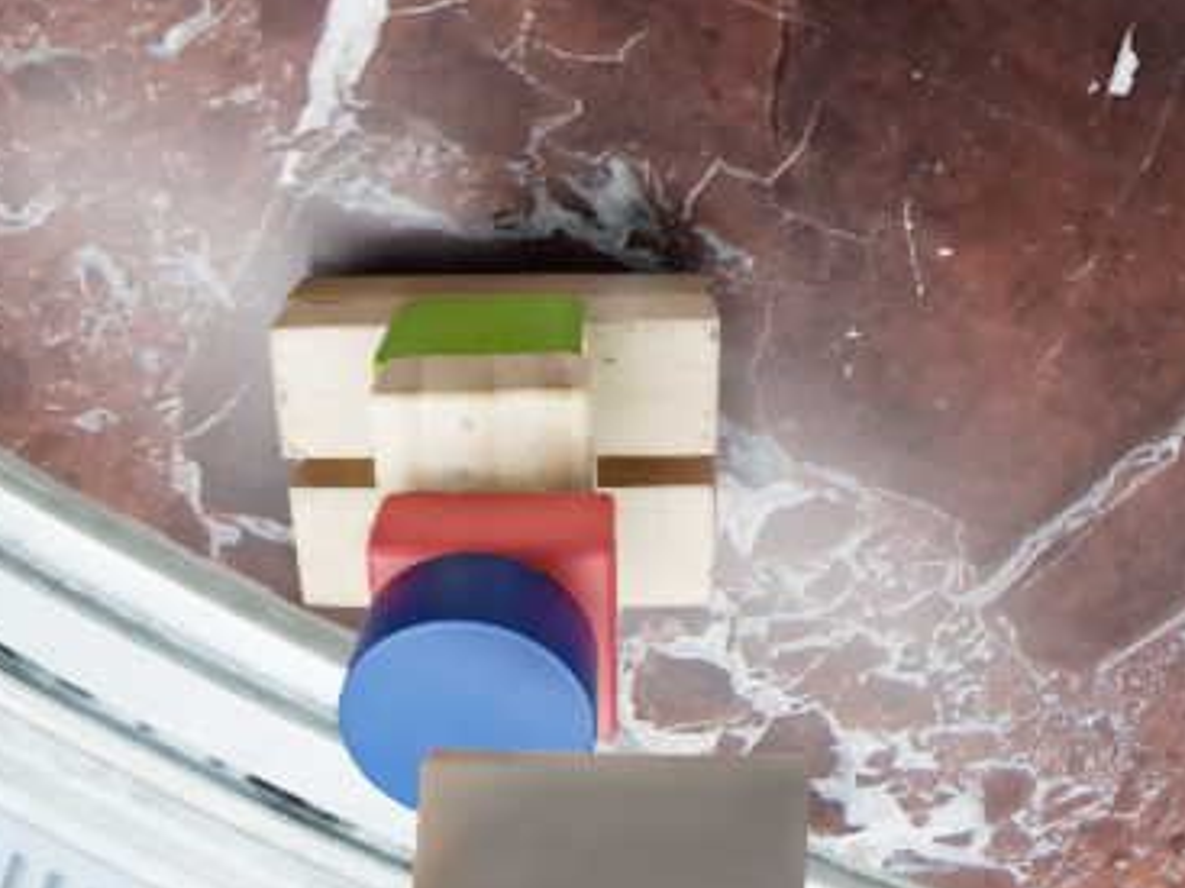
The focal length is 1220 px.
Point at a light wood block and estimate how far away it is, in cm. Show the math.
Location: (414, 418)
Edge pixels: (371, 430), (593, 417)
Span in the image = √((593 − 371)² + (430 − 417)²) = 222 px
True span ≈ 2.9 cm
Distance = focal length × true span / span in the image = 1220 × 2.9 / 222 = 15.9 cm
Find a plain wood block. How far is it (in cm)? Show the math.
Location: (582, 289)
Edge pixels: (291, 291), (703, 282)
Span in the image = √((703 − 291)² + (291 − 282)²) = 412 px
True span ≈ 7.4 cm
Distance = focal length × true span / span in the image = 1220 × 7.4 / 412 = 21.9 cm
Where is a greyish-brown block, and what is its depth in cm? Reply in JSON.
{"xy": [540, 870], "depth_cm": 8.7}
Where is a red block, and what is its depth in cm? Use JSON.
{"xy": [531, 521], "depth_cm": 15.1}
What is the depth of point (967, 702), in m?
0.256
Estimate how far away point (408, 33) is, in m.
0.207
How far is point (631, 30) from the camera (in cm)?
20.5
